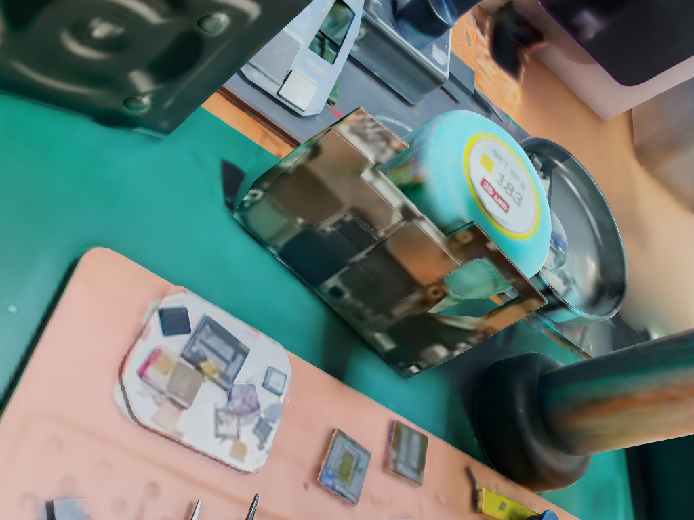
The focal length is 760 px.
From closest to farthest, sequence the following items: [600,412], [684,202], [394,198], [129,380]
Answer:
1. [129,380]
2. [394,198]
3. [600,412]
4. [684,202]

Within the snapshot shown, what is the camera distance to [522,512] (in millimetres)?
205

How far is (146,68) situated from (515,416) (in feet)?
0.421

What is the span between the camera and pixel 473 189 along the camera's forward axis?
0.184 m

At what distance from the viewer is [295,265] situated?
18.6 centimetres

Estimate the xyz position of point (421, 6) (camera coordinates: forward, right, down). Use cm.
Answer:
(22.2, 2.2, -7.4)

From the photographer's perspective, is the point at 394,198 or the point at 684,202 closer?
the point at 394,198

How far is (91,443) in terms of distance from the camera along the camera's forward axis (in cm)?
13.8

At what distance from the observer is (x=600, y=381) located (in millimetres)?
197

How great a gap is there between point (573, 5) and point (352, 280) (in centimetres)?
16.1

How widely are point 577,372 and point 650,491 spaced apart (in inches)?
3.24

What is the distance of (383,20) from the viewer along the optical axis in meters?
0.225

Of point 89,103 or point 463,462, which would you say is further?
point 463,462

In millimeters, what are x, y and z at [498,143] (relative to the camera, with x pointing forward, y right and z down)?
(199, 39, -30)

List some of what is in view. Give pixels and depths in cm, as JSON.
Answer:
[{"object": "circuit board", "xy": [320, 187], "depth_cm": 17.3}, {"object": "grey chip", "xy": [403, 460], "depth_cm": 18.5}]

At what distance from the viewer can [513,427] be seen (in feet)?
0.672

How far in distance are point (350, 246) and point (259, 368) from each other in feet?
0.120

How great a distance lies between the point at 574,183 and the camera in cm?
29.0
